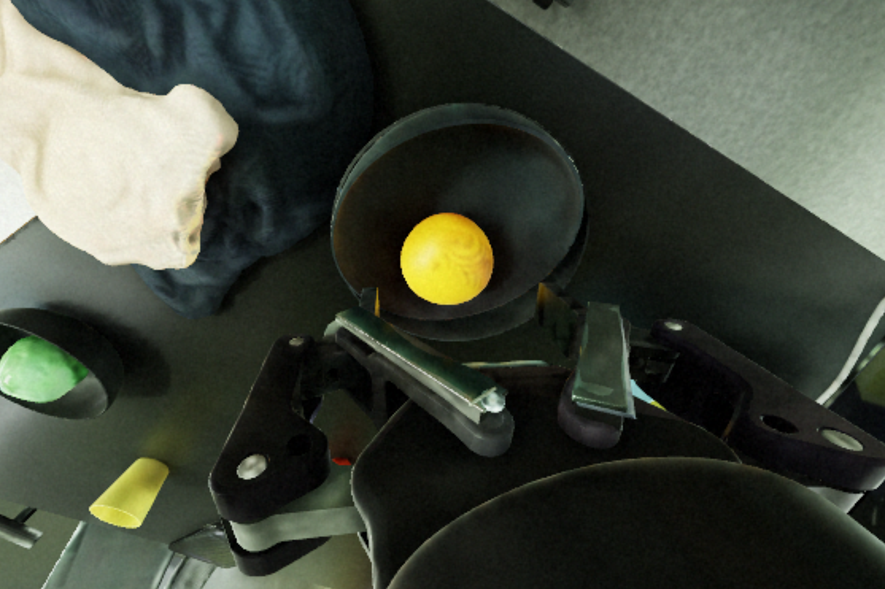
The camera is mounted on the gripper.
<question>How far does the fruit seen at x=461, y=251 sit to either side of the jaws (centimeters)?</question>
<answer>Right 1.4cm</answer>
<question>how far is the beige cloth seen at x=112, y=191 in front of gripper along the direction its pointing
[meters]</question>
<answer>0.038m</answer>
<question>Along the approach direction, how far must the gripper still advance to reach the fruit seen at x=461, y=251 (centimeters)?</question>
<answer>5.0cm</answer>
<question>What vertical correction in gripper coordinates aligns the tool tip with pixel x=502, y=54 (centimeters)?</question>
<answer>Up 12.4cm</answer>
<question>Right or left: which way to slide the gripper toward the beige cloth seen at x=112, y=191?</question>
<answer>Left</answer>
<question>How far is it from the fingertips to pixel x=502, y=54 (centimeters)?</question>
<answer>16.1cm</answer>
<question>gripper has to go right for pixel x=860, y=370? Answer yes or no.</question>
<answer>Yes</answer>
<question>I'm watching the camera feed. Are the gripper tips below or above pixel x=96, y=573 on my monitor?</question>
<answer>Above</answer>
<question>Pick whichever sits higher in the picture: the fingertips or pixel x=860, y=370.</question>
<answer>The fingertips</answer>
